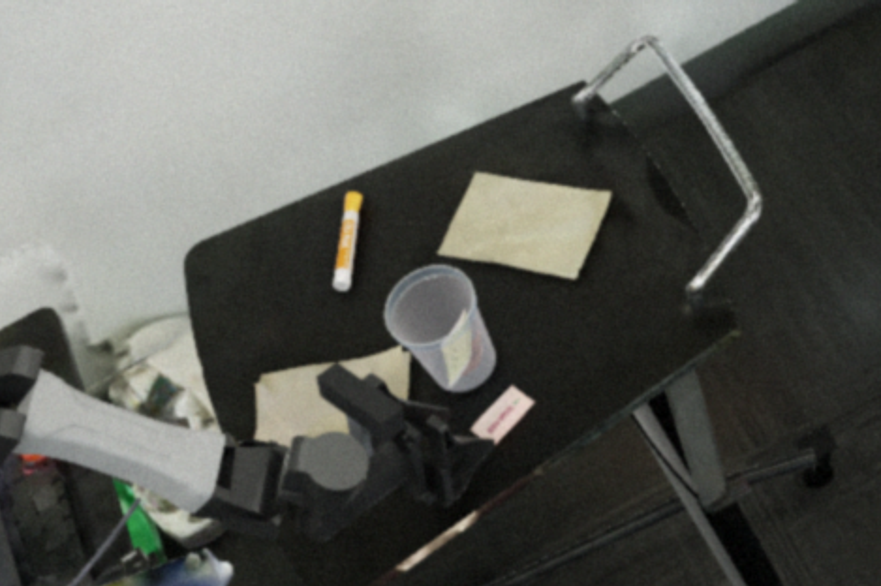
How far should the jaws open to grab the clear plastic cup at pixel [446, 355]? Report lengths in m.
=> 0.08 meters
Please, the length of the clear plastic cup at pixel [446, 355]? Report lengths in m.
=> 0.13 meters
